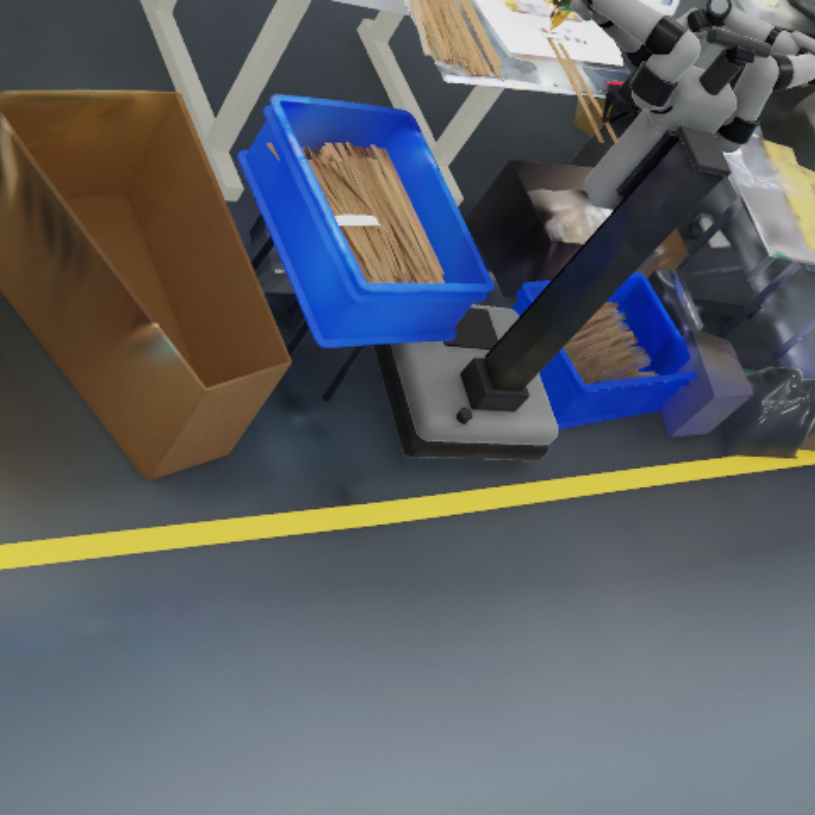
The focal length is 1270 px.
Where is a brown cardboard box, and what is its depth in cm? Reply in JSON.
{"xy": [145, 301], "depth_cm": 341.9}
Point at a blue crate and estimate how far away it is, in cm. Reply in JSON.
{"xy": [323, 255], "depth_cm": 298.4}
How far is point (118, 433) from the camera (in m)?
3.120
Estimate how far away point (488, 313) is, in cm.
384.3
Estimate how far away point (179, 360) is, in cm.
283.3
